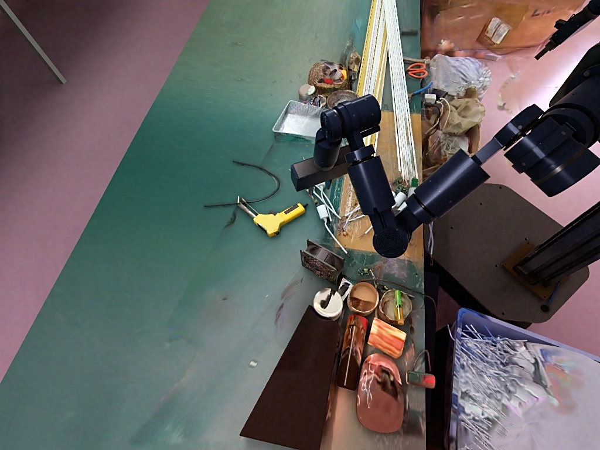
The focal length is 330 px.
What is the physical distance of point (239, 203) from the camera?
108.4cm

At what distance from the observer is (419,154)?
3.822ft

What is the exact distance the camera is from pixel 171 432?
2.604ft

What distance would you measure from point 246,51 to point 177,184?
77.4 cm

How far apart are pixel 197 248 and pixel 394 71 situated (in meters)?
1.065

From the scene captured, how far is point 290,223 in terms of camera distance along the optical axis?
1058 mm

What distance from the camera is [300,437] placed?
2.352 ft

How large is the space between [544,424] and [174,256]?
1.200m

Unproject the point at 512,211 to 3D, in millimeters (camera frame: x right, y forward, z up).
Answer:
(941, 1451, 61)

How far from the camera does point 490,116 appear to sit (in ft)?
7.433

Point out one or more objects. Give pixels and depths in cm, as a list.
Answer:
- open brown cylinder [362, 302]: 89.8 cm
- black fan [326, 265]: 86.2 cm

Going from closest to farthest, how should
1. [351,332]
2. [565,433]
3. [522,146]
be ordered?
[522,146] → [351,332] → [565,433]

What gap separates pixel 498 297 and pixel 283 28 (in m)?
1.537

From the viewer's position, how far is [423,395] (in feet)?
2.630

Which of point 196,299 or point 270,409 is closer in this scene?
point 270,409

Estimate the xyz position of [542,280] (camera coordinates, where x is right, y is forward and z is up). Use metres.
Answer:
(0.874, 1.182, -0.200)

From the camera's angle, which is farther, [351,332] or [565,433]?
[565,433]

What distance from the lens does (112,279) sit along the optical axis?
0.997 metres
